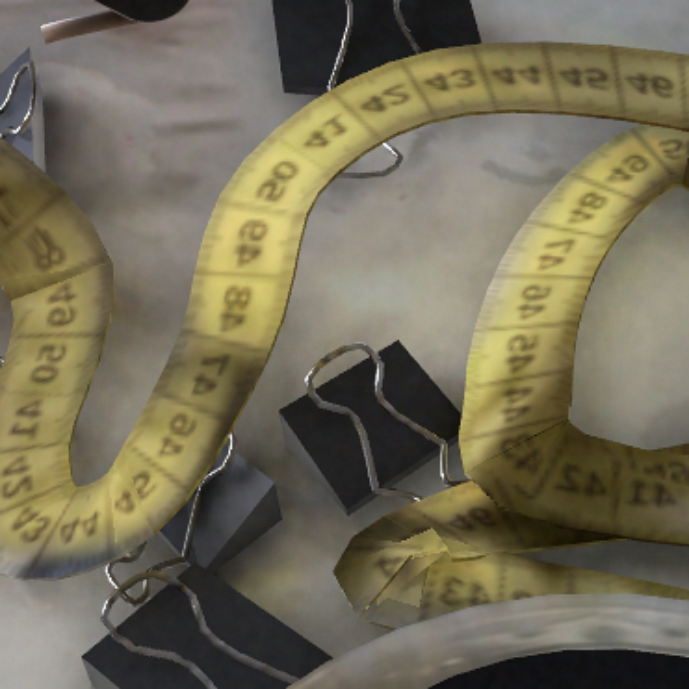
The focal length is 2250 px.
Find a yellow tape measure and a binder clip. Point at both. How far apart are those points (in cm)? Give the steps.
Yellow tape measure: pixel (572, 493), depth ≈ 32.2 cm
Binder clip: pixel (396, 398), depth ≈ 34.4 cm
Gap in the image plane ≈ 2.8 cm
Depth gap = 34.4 - 32.2 = 2.2 cm
Straight-line distance = √(gap in the image plane² + depth gap²) = √(2.8² + 2.2²) = 3.6 cm
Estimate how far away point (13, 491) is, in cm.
33.0
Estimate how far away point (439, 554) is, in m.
0.310
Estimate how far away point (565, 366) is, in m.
0.334
